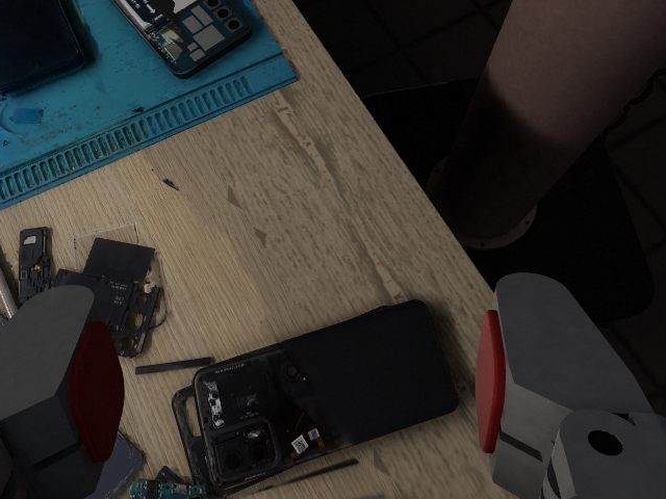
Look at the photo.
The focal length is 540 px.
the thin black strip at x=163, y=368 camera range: 0.352 meters.
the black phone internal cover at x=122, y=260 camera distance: 0.375 meters.
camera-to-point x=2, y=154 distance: 0.402 meters.
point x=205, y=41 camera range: 0.425 meters.
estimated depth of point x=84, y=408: 0.124 meters.
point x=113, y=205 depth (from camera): 0.391 meters.
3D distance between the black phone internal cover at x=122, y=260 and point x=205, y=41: 0.187 meters.
